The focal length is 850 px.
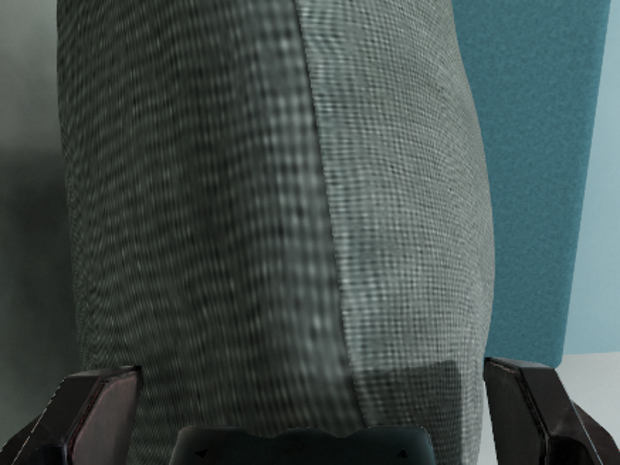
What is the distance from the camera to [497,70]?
111.1 centimetres

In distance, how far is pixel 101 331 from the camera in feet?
0.74

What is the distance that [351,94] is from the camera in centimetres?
21.0

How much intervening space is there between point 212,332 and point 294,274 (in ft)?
0.08

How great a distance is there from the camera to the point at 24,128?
0.36 meters

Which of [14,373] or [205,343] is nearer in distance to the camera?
[205,343]

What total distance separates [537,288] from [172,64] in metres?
1.17

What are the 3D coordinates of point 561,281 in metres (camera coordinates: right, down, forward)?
(0.388, 0.075, 1.309)

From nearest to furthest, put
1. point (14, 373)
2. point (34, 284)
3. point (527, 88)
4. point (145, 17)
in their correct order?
point (145, 17) < point (14, 373) < point (34, 284) < point (527, 88)

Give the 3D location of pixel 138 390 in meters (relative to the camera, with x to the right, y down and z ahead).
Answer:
(-0.039, 0.036, 0.197)

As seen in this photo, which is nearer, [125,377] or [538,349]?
[125,377]

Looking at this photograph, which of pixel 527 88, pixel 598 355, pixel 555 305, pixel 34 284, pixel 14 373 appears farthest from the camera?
pixel 598 355

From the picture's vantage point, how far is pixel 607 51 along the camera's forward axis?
118.1cm

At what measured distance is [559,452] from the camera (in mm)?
145

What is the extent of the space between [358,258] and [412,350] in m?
0.02

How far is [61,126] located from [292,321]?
0.386 feet

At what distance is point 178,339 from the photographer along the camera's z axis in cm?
20.0

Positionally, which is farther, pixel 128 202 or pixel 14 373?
pixel 14 373

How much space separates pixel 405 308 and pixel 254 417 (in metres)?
0.04

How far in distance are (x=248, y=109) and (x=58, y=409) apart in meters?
0.08

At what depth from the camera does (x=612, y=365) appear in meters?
1.44

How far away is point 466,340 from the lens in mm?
210

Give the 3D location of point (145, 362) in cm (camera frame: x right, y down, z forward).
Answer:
(-4.0, 3.2, 21.0)
